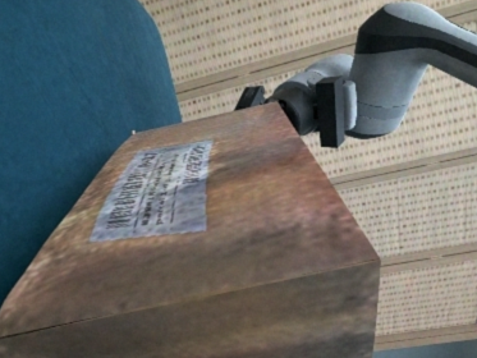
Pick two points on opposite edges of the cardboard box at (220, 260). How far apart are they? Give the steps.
True size ≈ 15.6 cm
Endpoints: (16, 282), (372, 245)
Size in the image = √((372 - 16)² + (282 - 245)²) = 358 px
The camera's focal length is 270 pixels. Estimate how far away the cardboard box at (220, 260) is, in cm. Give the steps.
Depth = focal length × true size / size in the image = 270 × 15.6 / 358 = 11.8 cm
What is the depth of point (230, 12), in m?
0.999
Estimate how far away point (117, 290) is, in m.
0.112
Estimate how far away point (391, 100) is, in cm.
38.3
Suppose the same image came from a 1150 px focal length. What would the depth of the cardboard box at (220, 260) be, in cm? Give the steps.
Depth = focal length × true size / size in the image = 1150 × 15.6 / 358 = 50.1 cm
